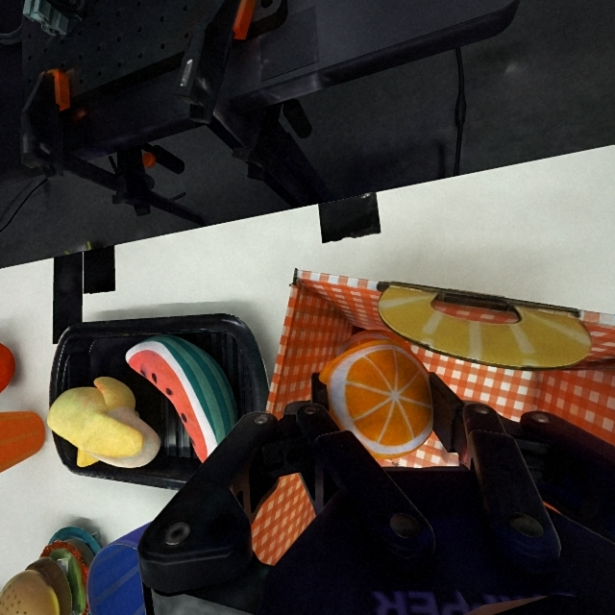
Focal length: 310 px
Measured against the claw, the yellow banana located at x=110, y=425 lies left.
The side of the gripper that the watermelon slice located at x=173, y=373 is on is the left.
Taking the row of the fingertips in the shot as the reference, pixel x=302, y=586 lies below it.
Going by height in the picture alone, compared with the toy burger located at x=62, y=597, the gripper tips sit higher.
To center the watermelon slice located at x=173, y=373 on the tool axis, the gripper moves 14 cm to the left and 3 cm down.
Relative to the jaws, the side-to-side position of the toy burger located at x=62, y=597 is 26 cm to the left.
